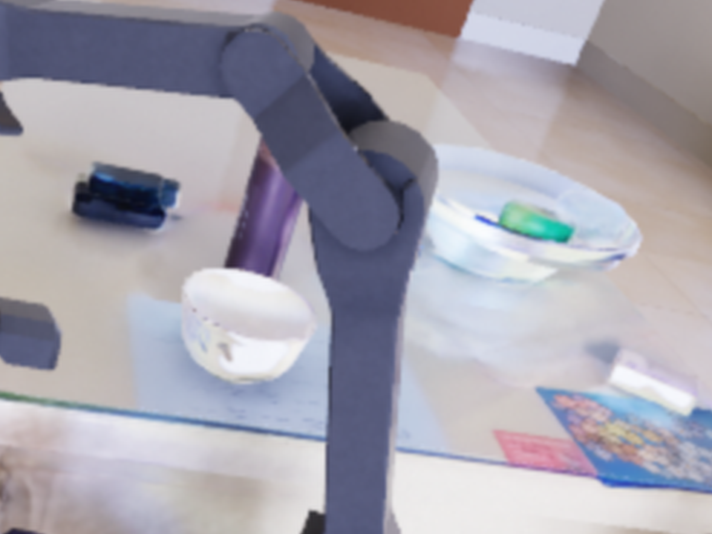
Give the depth of the dark rounded block at x=122, y=200 relative to the camera. Give it in m. Roughly is fine. Leave out the unit.
Answer: 1.2
Need depth of the blue flower-patterned rectangle at x=704, y=454 from the camera. Give it in m. Roughly is fine. Leave out the unit.
Answer: 1.1
Depth estimate for the white round container at x=240, y=324, please. Give it in m. Roughly is fine. Leave out the unit.
Answer: 1.0
If I'm looking through this camera, how far away is pixel x=125, y=137? Give it in m. Roughly is fine. Leave out the unit.
Answer: 1.4
